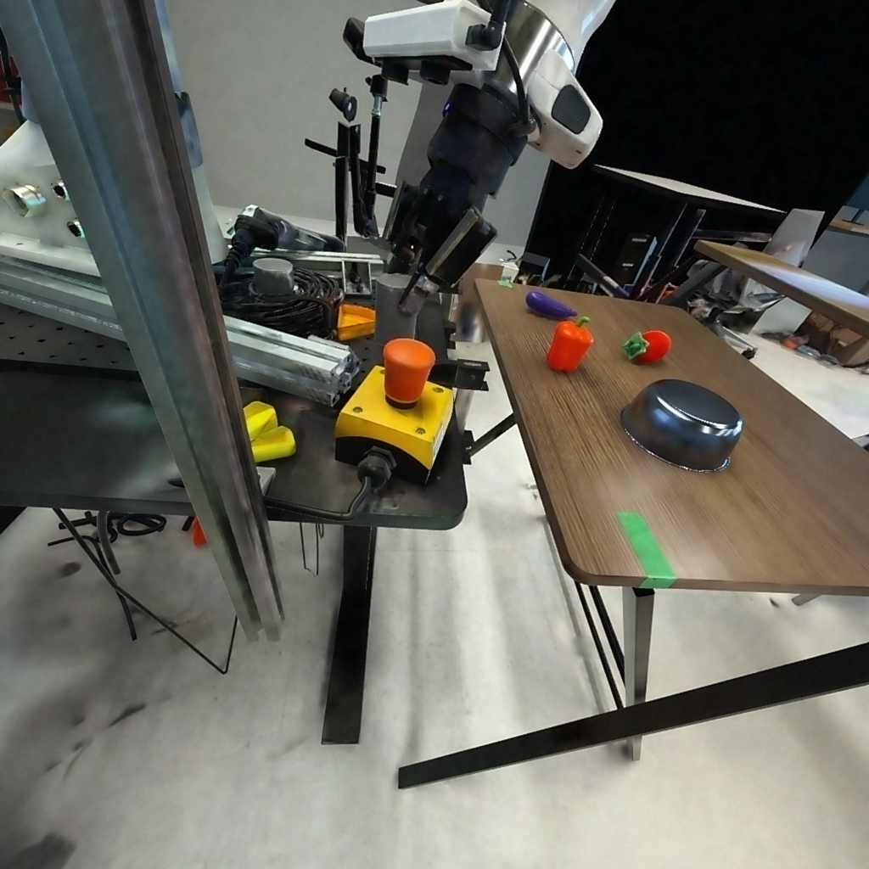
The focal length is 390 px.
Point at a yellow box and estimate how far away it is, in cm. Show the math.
Position in the image: (397, 445)
Edges: (370, 479), (422, 342)
Span in the image = √((422 − 370)² + (479 − 342)²) = 147 px
Real span ≈ 10.7 cm
Depth = focal length × real span / span in the image = 390 × 10.7 / 147 = 28.4 cm
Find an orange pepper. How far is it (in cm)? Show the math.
Position in the image: (572, 342)
Edges: (562, 369), (580, 318)
Span in the image = √((580 − 562)² + (369 − 318)²) = 54 px
Real span ≈ 6.5 cm
Depth = focal length × real span / span in the image = 390 × 6.5 / 54 = 46.9 cm
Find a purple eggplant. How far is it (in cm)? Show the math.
Position in the image: (545, 307)
Edges: (526, 295), (568, 317)
Span in the image = √((568 − 526)² + (317 − 295)²) = 47 px
Real span ≈ 8.0 cm
Depth = focal length × real span / span in the image = 390 × 8.0 / 47 = 66.4 cm
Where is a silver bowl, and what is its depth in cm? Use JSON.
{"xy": [707, 439], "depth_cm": 37.7}
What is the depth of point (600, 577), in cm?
28.4
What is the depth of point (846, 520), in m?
0.37
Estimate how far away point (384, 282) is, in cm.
36.9
